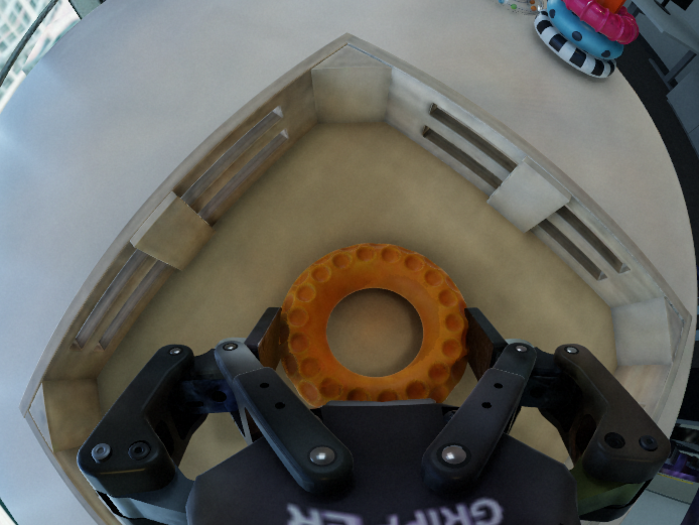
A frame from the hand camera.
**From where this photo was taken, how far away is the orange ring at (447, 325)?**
Close to 12.9 centimetres.

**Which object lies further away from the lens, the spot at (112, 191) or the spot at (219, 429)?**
It's the spot at (112, 191).

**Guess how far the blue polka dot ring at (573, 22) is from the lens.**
The camera is 18.2 centimetres from the blue polka dot ring at (573, 22).

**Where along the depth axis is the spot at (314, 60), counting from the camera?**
The spot at (314, 60) sits about 14.7 centimetres away.

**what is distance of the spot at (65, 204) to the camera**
Roughly 18.7 centimetres from the viewpoint.

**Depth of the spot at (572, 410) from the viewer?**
It's roughly 8.5 centimetres from the lens.

